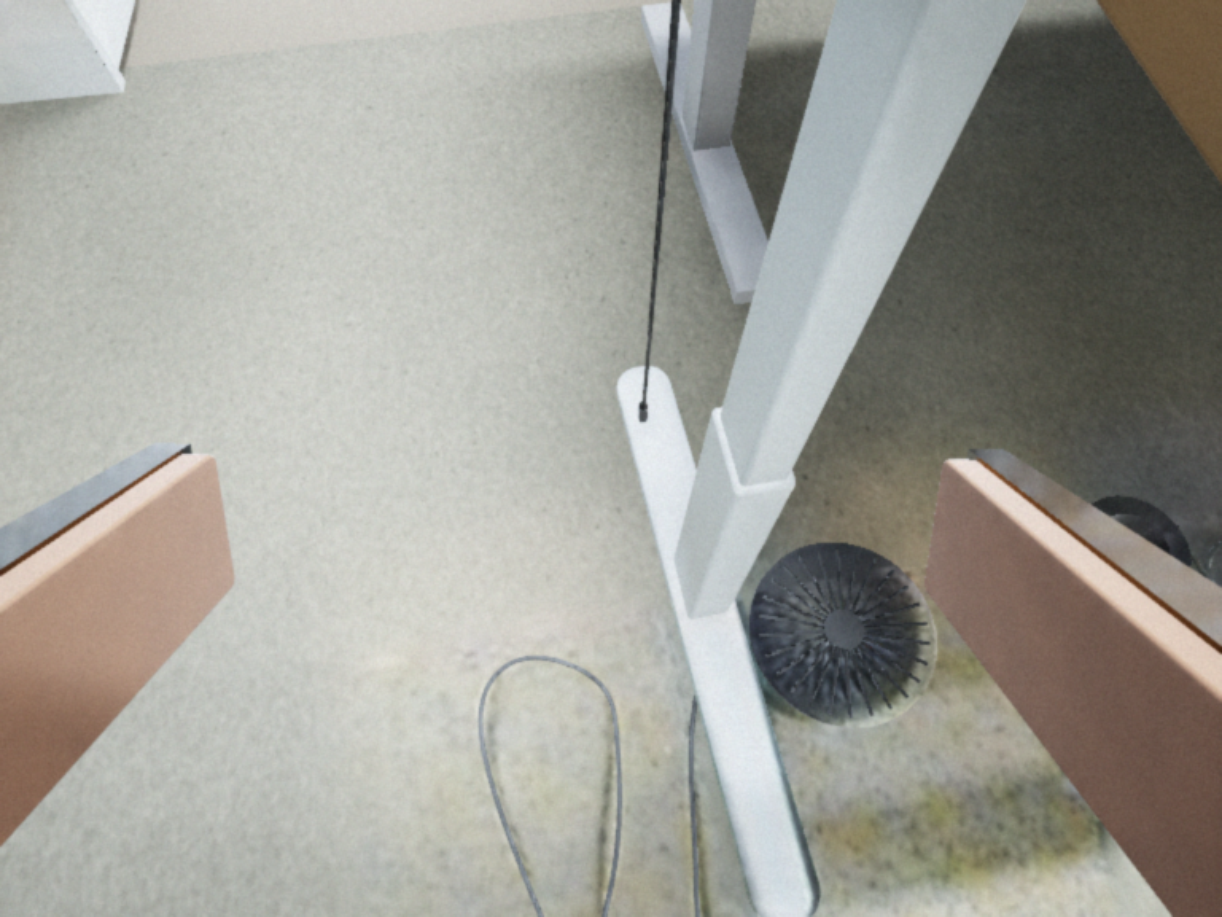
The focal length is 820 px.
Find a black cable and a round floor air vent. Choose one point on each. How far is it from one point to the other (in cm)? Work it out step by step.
Black cable: at (673, 66), depth ≈ 52.7 cm
Round floor air vent: at (839, 604), depth ≈ 97.1 cm
Gap in the image plane ≈ 48.4 cm
Depth gap = 97.1 - 52.7 = 44.4 cm
Straight-line distance = sqrt(gap in the image plane^2 + depth gap^2) = sqrt(48.4^2 + 44.4^2) = 65.7 cm
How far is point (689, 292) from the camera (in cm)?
119.9
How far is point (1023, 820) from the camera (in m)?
0.885
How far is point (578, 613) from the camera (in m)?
0.982
